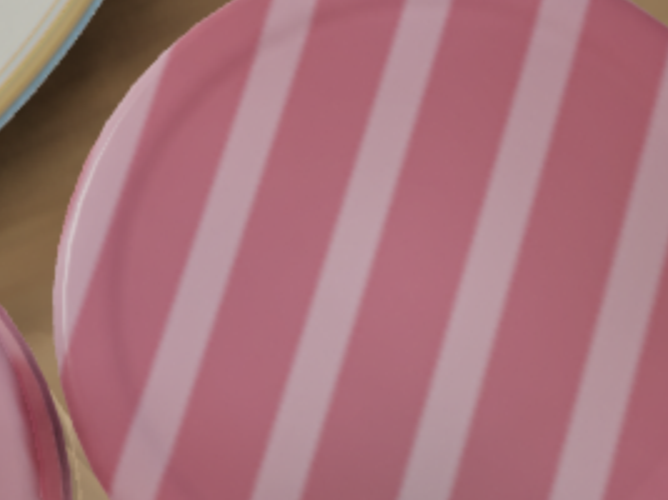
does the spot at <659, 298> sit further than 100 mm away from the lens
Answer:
yes
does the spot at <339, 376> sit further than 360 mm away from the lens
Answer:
no
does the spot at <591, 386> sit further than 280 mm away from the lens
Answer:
no
